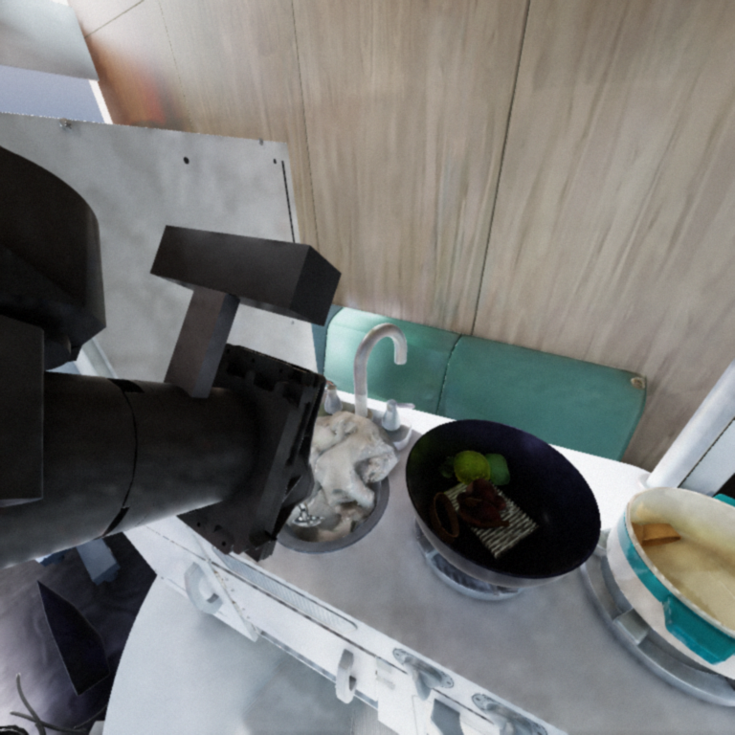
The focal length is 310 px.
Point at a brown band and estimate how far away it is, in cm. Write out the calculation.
Pixel: (433, 515)
Edges: (435, 494), (451, 542)
Size in pixels = √((451 - 435)² + (542 - 494)²) = 51 px
True size ≈ 5.0 cm
Distance = focal length · true size / size in pixels = 310 · 5.0 / 51 = 30.4 cm
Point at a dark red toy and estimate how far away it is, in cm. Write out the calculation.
Pixel: (480, 508)
Edges: (477, 478), (486, 529)
Size in pixels = √((486 - 477)² + (529 - 478)²) = 52 px
True size ≈ 4.9 cm
Distance = focal length · true size / size in pixels = 310 · 4.9 / 52 = 29.2 cm
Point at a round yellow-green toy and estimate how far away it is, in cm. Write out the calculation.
Pixel: (475, 461)
Edges: (438, 468), (508, 468)
Size in pixels = 508 - 438 = 70 px
True size ≈ 7.6 cm
Distance = focal length · true size / size in pixels = 310 · 7.6 / 70 = 33.7 cm
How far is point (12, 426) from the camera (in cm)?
5.4
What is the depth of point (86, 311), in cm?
10.3
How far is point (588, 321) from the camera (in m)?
1.276
